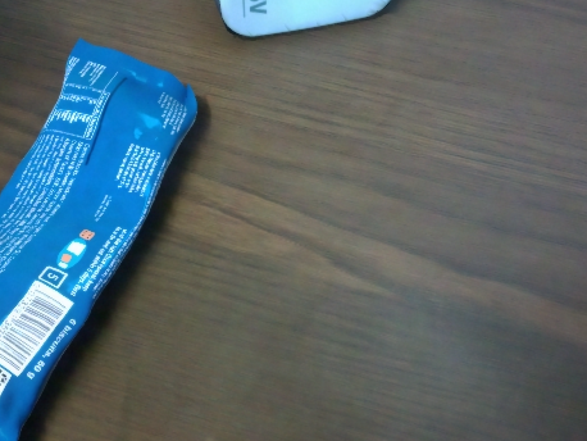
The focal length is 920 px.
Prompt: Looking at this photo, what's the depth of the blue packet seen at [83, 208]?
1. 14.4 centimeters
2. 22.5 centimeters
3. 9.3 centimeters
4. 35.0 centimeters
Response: 4

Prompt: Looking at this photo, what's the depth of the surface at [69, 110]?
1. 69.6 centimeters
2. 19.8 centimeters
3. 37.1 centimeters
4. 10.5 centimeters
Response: 3

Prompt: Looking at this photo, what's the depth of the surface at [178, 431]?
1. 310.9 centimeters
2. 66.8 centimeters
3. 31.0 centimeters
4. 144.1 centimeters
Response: 3

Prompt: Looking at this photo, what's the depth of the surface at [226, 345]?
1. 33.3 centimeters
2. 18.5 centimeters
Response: 1

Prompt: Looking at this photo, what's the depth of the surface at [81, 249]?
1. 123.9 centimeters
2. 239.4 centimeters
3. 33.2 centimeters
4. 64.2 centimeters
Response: 3

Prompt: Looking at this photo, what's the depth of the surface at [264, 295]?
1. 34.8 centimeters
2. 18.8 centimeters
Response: 1

